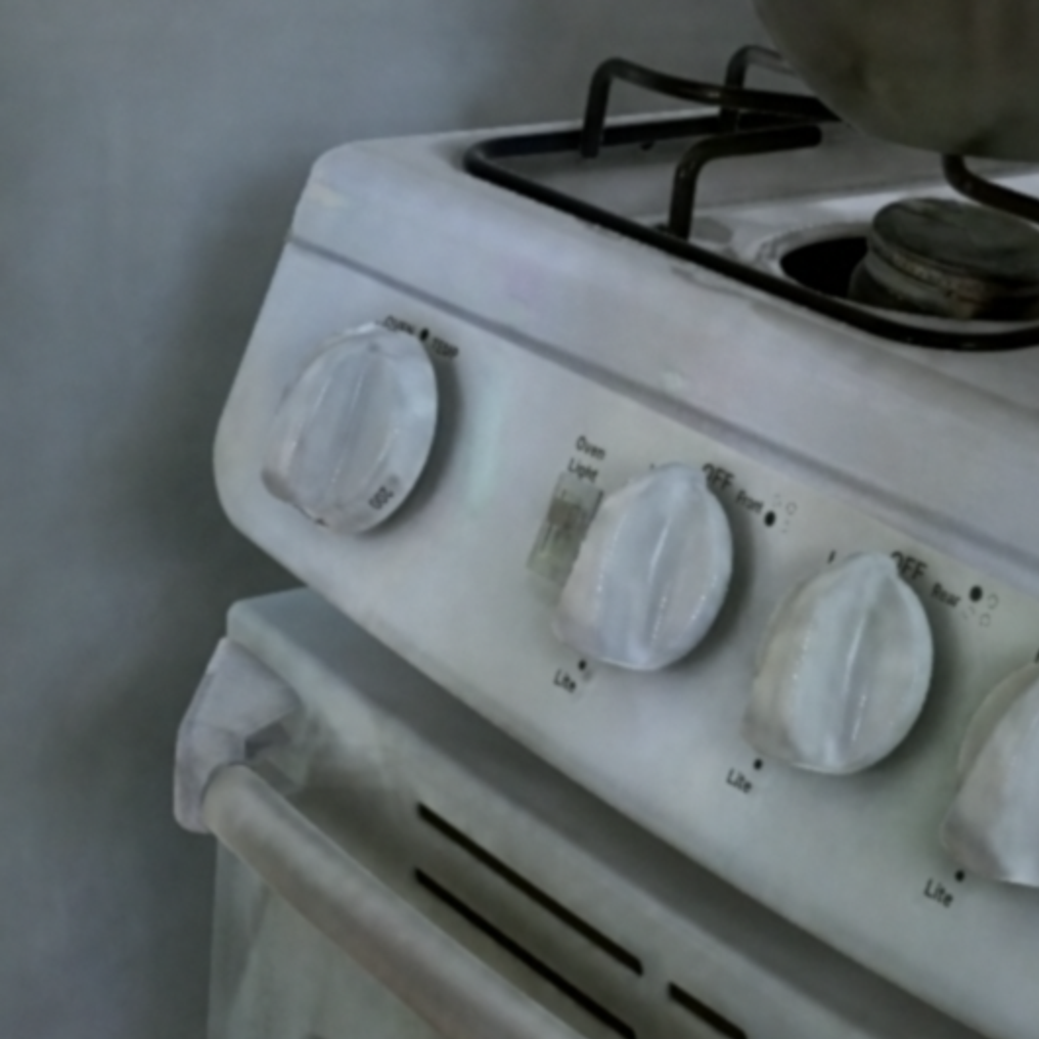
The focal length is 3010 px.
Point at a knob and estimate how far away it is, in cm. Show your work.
Pixel: (366, 441)
Endpoints: (320, 527), (388, 323)
Apparent span = √((388 - 320)² + (527 - 323)²) = 215 px
Actual span ≈ 6.1 cm
Depth = focal length × actual span / apparent span = 3010 × 6.1 / 215 = 85.4 cm
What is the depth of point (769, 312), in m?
0.786
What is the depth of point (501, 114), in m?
1.077
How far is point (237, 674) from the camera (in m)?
0.924
